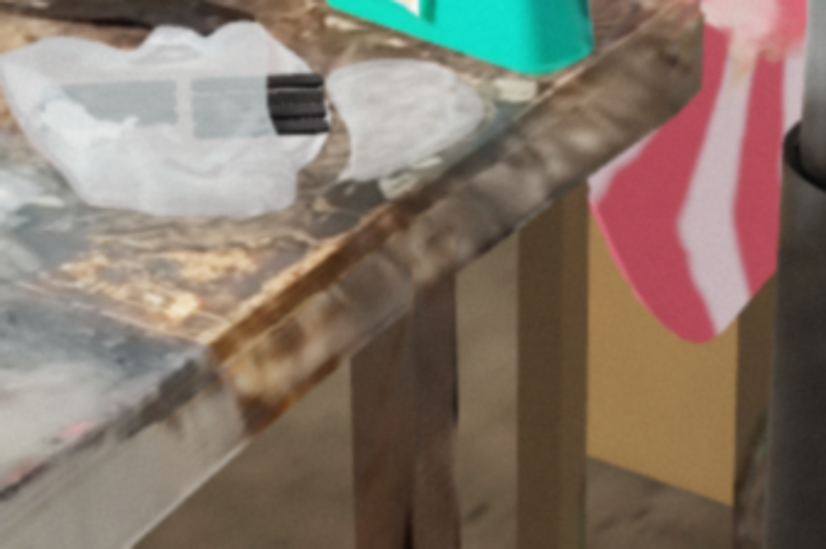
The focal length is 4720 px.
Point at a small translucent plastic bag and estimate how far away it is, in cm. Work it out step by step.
Location: (395, 99)
Opposite edges: (345, 126), (472, 89)
Size in pixels = sqrt((472 - 345)^2 + (126 - 89)^2) = 132 px
True size ≈ 9.1 cm
Distance from the camera = focal length * true size / size in pixels = 4720 * 9.1 / 132 = 325.4 cm
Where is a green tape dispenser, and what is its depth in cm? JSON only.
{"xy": [525, 6], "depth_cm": 313.9}
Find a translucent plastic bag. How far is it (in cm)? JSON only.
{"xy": [64, 91], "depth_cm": 302.2}
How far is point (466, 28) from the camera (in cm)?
317.5
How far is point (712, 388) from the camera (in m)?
4.186
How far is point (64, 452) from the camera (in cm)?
268.2
